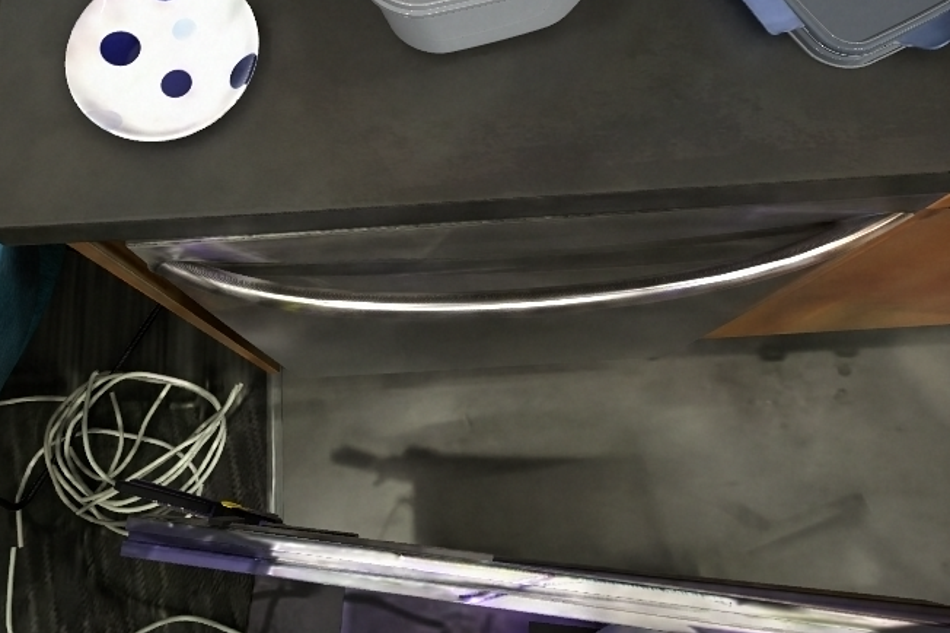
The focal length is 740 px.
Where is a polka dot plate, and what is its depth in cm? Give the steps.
Position in the image: (124, 76)
Edge pixels: (65, 53), (257, 53)
Size in pixels = 257 - 65 = 192 px
Actual size ~ 13.9 cm
Distance = focal length * actual size / size in pixels = 740 * 13.9 / 192 = 53.6 cm
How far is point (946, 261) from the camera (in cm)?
79.6
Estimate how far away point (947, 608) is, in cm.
47.6
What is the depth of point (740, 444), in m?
1.261
